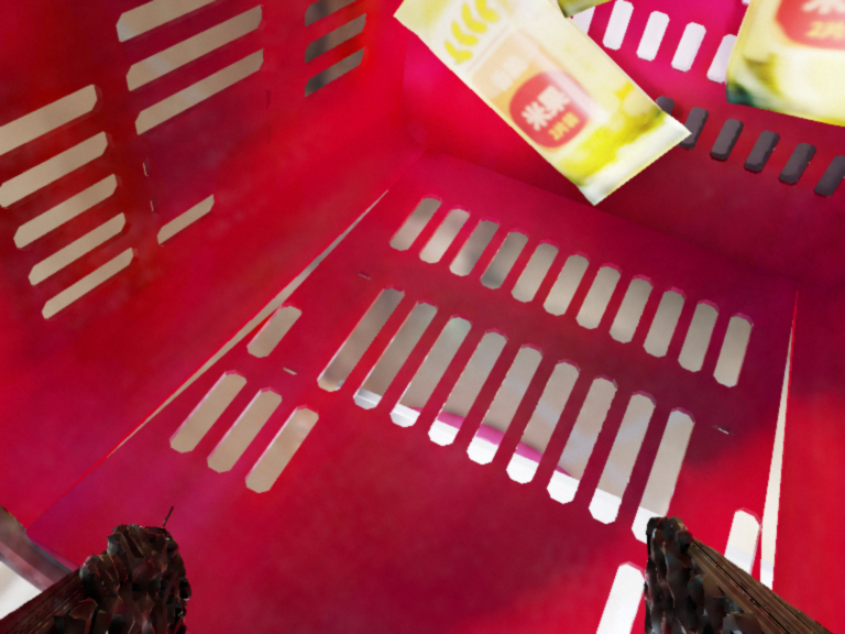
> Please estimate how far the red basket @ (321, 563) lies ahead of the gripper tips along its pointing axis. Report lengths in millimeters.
74 mm.
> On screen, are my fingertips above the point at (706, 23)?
No.
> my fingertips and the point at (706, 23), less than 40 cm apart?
Yes.
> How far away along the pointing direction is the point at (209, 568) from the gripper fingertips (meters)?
0.071 m.
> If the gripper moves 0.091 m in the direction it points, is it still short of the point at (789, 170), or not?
Yes.
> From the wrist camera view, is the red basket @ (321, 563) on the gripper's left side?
Yes.
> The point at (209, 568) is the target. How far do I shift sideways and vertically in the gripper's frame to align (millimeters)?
52 mm left, 70 mm down.
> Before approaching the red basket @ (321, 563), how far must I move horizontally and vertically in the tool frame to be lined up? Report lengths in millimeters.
24 mm left, 71 mm down.
